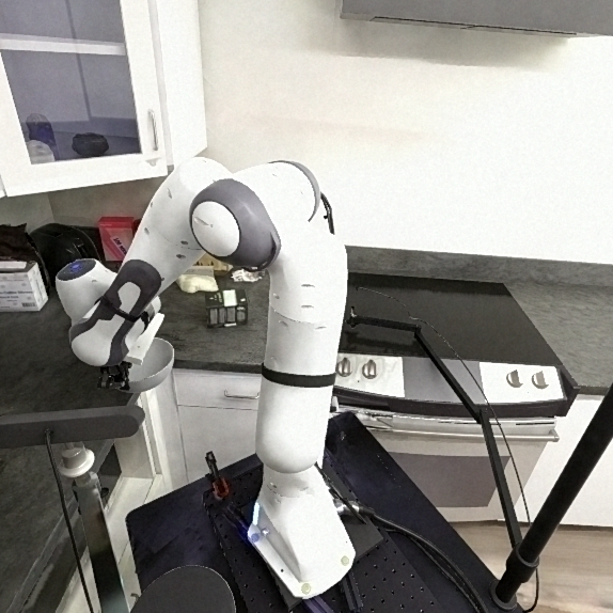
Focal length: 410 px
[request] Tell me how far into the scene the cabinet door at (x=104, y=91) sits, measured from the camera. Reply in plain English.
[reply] Roughly 3.2 feet from the viewpoint.
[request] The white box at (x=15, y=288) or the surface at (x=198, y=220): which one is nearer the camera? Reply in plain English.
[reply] The surface at (x=198, y=220) sits closer.
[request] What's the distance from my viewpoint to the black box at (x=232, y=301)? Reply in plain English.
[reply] The depth is 4.3 feet.
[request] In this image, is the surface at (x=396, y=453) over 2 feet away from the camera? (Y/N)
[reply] Y.
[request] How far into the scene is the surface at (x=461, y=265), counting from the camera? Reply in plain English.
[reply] 5.6 feet, roughly.
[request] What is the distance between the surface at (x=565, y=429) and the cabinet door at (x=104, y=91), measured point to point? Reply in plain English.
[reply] Roughly 5.5 feet in a straight line.
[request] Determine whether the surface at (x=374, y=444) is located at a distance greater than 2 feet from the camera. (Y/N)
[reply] Y.
